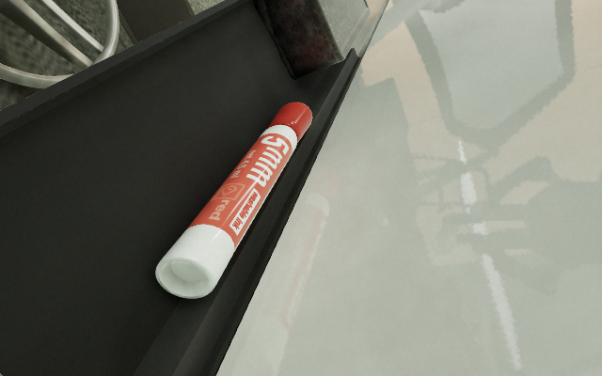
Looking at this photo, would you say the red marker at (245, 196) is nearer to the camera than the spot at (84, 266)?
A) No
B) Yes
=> A
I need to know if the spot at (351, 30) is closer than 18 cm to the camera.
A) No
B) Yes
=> A
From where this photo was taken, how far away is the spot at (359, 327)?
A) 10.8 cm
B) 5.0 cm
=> A
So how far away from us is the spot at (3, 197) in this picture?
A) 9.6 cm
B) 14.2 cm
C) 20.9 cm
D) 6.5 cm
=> A
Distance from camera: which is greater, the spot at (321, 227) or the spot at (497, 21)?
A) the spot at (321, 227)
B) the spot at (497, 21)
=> B
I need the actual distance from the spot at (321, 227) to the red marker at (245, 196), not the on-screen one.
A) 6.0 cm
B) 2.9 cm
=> B
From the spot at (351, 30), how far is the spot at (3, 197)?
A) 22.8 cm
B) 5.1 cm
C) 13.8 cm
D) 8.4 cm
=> A
